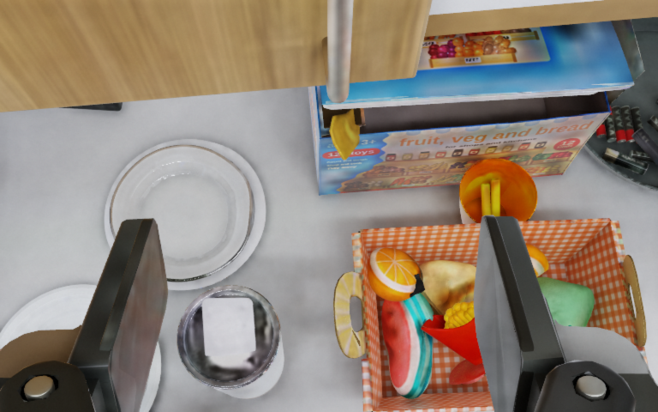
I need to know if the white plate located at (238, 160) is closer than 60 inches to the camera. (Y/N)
Y.
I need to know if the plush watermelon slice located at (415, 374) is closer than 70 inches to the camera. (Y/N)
Y.
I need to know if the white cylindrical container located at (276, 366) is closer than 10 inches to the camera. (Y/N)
N.
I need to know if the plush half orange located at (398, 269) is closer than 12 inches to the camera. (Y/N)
N.
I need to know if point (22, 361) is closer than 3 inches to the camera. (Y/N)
N.
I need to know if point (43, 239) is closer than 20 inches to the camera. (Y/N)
N.
